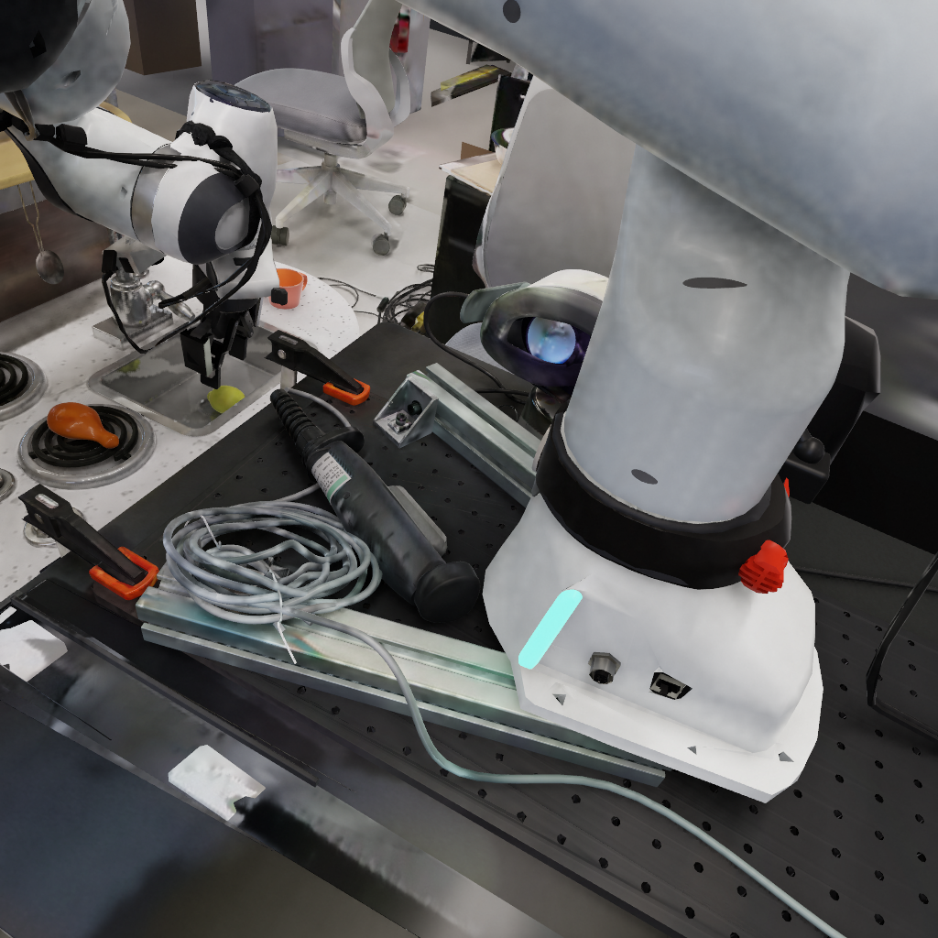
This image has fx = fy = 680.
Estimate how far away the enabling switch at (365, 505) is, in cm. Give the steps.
Real span ≈ 4.6 cm
Edges: (342, 525), (390, 486)
Span in the image = √((390 - 342)² + (525 - 486)²) = 62 px
Distance from the camera = focal length · real span / span in the image = 680 · 4.6 / 62 = 50.5 cm
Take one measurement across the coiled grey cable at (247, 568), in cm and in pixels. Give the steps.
Real span ≈ 12.2 cm
Edges: (175, 579), (370, 552)
Span in the image = √((370 - 175)² + (579 - 552)²) = 197 px
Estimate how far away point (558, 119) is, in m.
1.137
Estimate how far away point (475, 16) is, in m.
0.210
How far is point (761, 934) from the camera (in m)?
0.366
